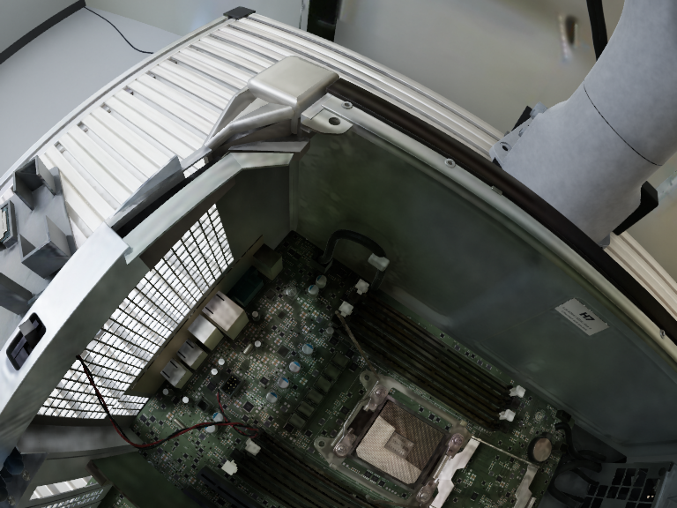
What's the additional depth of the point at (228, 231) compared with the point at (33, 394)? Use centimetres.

Roughly 10.7 cm farther from the camera.

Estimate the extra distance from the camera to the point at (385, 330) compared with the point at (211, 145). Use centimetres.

11.2 cm.

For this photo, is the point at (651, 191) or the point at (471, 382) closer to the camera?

It's the point at (471, 382).

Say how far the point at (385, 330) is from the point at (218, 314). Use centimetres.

Somewhere around 12.0 cm.

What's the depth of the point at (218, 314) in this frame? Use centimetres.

About 21.4 cm.

